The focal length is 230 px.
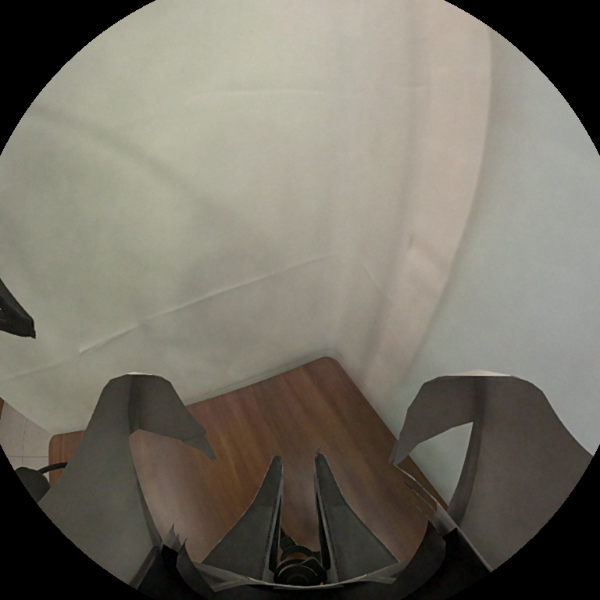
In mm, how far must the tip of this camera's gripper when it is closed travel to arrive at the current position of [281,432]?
196

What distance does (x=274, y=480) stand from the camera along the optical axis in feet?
0.240

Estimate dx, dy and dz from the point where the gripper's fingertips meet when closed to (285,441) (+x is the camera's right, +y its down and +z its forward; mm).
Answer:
(-18, 102, 161)

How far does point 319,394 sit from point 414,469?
0.175 meters

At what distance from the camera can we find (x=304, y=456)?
0.787ft

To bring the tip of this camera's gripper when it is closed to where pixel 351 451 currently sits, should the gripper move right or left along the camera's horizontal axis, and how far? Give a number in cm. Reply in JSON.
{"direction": "right", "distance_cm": 6.6}

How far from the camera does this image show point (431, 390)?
14 mm

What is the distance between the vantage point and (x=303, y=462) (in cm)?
23.4

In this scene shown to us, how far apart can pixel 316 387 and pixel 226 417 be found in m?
0.136

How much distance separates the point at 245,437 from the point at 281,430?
49 millimetres

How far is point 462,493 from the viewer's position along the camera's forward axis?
0.51 inches

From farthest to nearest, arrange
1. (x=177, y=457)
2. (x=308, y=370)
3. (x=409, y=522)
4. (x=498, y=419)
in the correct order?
(x=308, y=370) → (x=177, y=457) → (x=409, y=522) → (x=498, y=419)

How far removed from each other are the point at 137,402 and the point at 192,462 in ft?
1.043

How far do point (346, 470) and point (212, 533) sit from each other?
185 mm

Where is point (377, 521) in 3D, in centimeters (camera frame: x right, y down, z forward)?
(9.1, 25.9, 16.7)

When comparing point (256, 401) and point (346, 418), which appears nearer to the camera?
point (346, 418)

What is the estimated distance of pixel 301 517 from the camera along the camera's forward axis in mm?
179

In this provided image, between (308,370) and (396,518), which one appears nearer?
(396,518)

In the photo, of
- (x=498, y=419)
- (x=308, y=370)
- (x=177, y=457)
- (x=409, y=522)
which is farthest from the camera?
(x=308, y=370)

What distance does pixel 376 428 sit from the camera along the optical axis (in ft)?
0.866

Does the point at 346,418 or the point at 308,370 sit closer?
the point at 346,418

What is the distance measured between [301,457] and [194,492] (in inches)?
5.76

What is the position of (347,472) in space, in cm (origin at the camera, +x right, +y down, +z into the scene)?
(5.8, 21.1, 22.2)

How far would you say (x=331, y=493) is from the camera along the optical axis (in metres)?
0.064

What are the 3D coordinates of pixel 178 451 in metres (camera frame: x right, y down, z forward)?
(-0.164, 0.205, 0.231)

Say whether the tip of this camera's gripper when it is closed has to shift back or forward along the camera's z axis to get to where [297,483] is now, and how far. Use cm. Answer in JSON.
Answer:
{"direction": "forward", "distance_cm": 11.8}

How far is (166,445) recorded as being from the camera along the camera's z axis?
0.234 m
